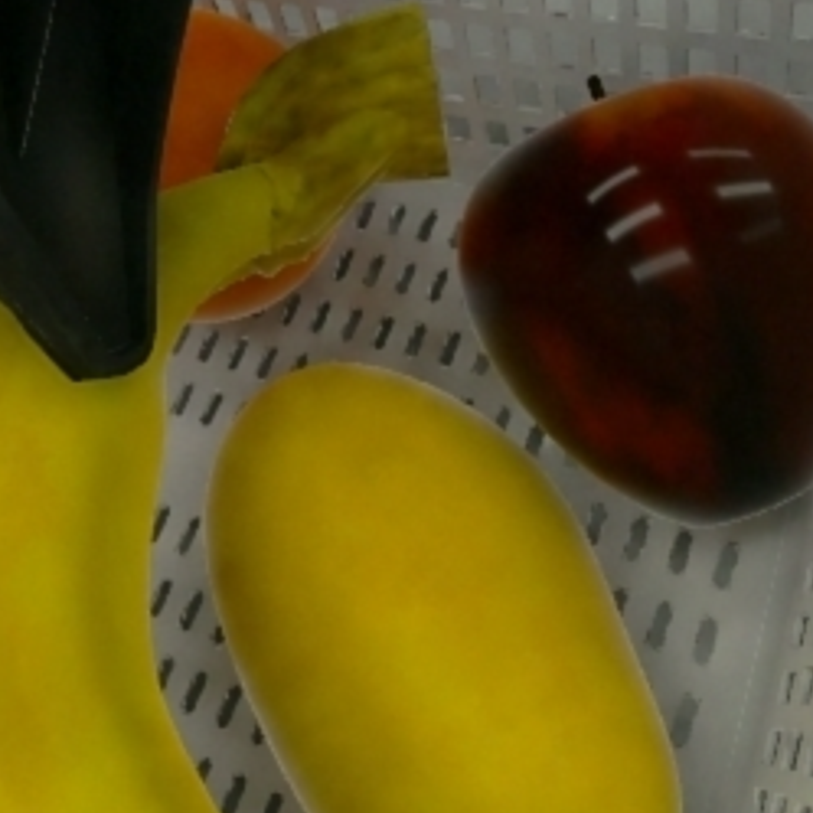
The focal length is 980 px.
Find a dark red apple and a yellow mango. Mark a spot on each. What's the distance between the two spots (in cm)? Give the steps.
Dark red apple: at (697, 380), depth: about 15.8 cm
Yellow mango: at (331, 582), depth: about 15.7 cm
Difference in the image plane: about 6.7 cm
Depth difference = 15.8 - 15.7 = 0.1 cm
Distance = sqrt(difference in the image plane^2 + depth difference^2) = sqrt(6.7^2 + 0.1^2) = 6.7 cm
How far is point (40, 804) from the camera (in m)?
0.09
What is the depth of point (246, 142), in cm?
16.8
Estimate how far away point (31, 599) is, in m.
0.11
